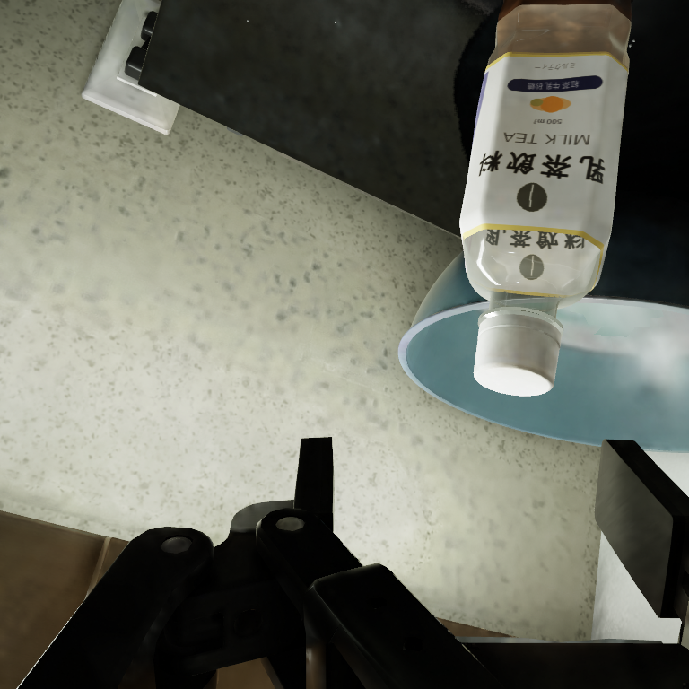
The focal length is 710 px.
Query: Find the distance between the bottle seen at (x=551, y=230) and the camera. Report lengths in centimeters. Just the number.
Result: 26.4
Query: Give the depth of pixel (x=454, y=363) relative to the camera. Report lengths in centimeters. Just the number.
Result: 60.9
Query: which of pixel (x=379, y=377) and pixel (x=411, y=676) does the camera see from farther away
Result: pixel (x=379, y=377)
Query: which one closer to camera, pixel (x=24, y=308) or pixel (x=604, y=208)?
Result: pixel (x=604, y=208)
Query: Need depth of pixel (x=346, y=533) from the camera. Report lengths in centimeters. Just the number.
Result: 55.8
